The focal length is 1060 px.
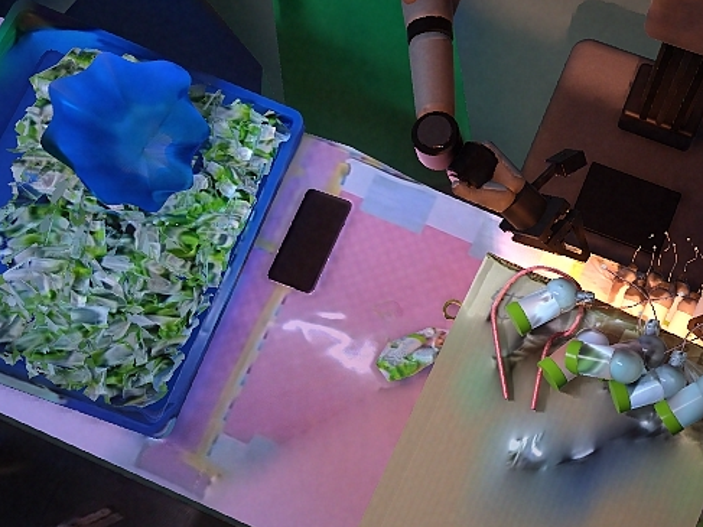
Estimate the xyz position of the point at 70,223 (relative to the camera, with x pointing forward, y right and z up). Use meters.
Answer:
(1.615, -0.427, 0.061)

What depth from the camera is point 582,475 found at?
1.096 meters

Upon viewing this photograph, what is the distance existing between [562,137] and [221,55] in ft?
2.510

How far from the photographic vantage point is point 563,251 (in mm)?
1414

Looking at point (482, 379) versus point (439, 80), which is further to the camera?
point (439, 80)

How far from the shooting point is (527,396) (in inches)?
44.23

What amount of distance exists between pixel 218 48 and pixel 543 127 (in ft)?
2.406

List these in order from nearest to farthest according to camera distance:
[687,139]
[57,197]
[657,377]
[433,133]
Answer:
1. [657,377]
2. [433,133]
3. [57,197]
4. [687,139]

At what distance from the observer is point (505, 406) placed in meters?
1.123

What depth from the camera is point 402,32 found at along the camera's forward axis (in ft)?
7.332

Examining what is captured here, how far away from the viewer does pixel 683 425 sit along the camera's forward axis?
1048 mm

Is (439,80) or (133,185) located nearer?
(439,80)

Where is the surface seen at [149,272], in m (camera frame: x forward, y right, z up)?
(1.600, -0.304, -0.013)

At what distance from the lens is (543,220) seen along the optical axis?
140.1 cm

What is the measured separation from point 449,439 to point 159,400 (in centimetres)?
67.4

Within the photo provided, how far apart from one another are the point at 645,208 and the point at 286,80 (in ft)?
2.640

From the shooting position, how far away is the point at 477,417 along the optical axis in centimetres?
112.2
